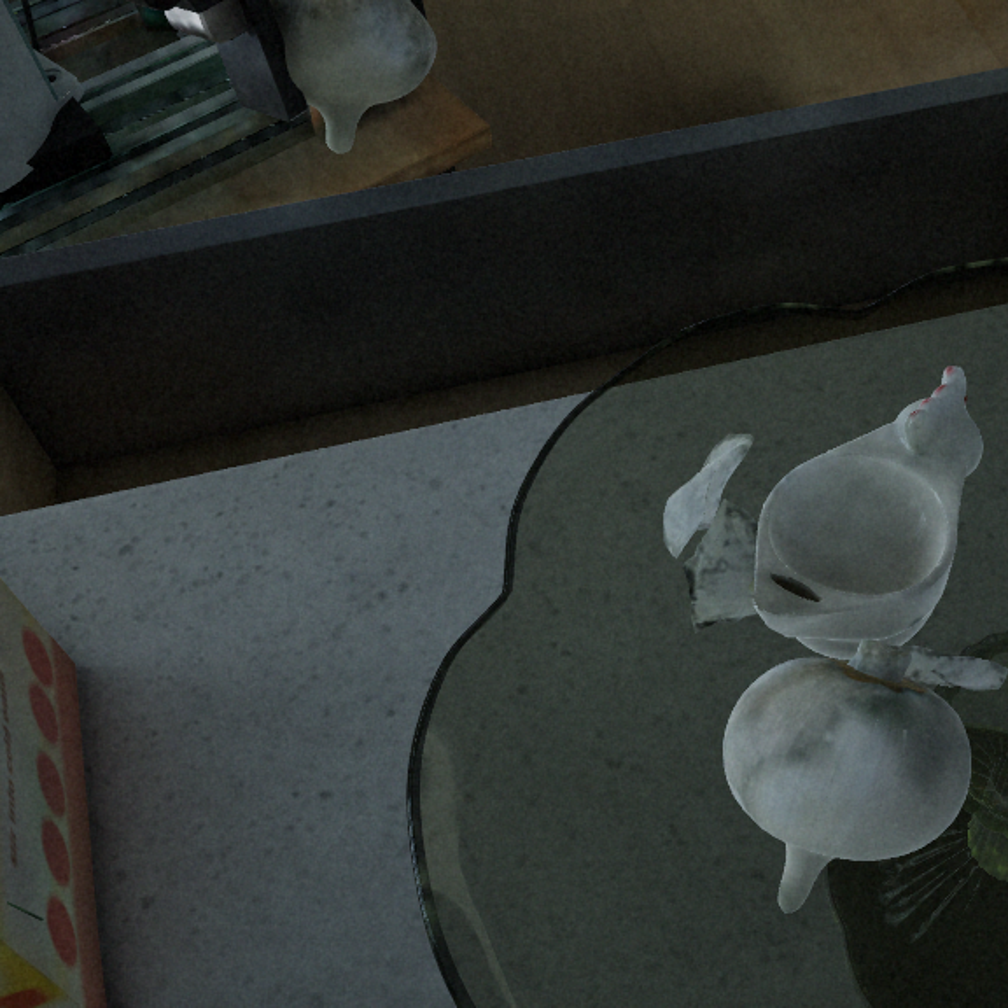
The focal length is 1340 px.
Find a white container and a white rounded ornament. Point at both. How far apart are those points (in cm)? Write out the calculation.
White container: at (819, 532), depth ≈ 34.6 cm
White rounded ornament: at (812, 783), depth ≈ 27.7 cm
Difference in the image plane ≈ 5.1 cm
Depth difference = 34.6 − 27.7 = 6.9 cm
Straight-line distance = √(difference in the image plane² + depth difference²) = √(5.1² + 6.9²) = 8.6 cm
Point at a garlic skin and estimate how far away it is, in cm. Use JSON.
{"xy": [730, 567], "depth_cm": 35.7}
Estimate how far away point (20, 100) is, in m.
0.827
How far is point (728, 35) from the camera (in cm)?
225.3
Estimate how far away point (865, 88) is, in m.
2.149
